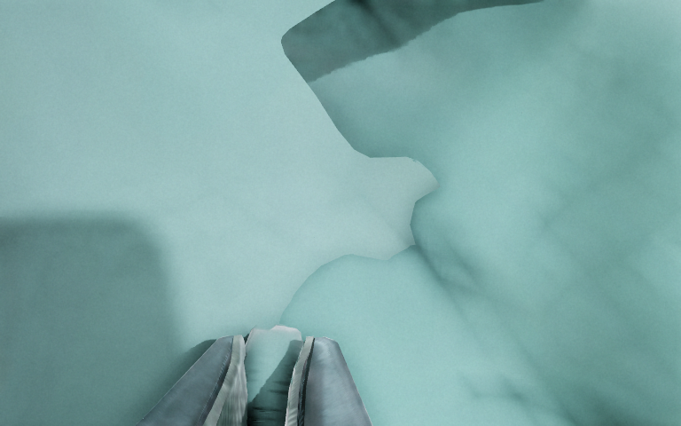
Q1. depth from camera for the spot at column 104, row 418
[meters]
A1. 0.116 meters

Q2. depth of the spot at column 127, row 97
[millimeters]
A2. 135 millimeters

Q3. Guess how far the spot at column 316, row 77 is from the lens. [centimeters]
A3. 19.4 centimeters

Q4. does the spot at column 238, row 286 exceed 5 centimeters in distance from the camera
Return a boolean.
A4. True

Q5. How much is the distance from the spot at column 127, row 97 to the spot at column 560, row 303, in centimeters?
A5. 7.7 centimeters

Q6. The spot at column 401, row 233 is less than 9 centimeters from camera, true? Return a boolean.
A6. False

